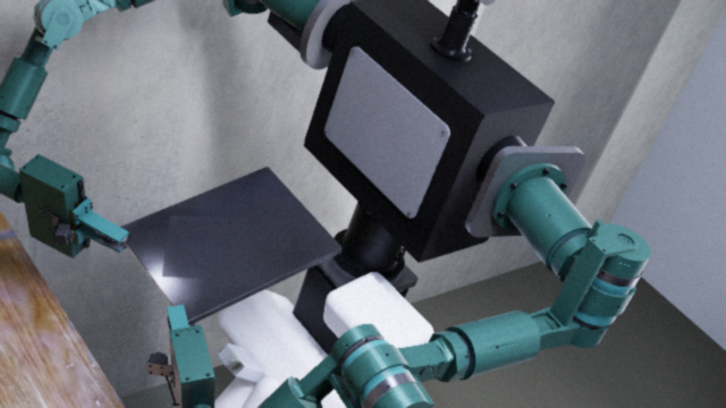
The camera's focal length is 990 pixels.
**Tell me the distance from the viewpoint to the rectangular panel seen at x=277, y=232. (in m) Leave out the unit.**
1.56

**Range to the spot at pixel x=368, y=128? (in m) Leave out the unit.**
1.56

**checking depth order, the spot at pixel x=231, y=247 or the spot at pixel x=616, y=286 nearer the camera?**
spot at pixel x=616, y=286

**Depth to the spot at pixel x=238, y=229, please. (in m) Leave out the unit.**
1.55

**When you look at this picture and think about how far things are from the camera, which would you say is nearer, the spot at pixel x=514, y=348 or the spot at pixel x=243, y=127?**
spot at pixel x=514, y=348

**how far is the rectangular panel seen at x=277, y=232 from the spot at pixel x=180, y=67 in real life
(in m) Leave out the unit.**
0.64

